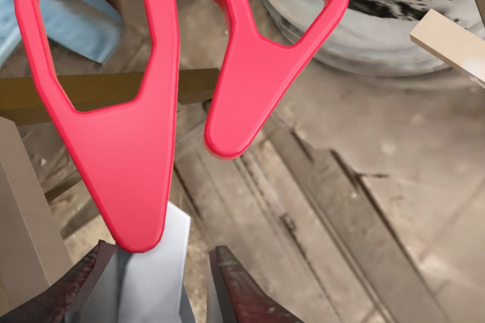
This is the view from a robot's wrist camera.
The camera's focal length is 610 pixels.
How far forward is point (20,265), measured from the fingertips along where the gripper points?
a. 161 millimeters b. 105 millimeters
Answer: b
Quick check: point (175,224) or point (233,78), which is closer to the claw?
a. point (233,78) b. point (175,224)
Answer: b
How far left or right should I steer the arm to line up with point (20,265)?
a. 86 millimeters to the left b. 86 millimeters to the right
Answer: a
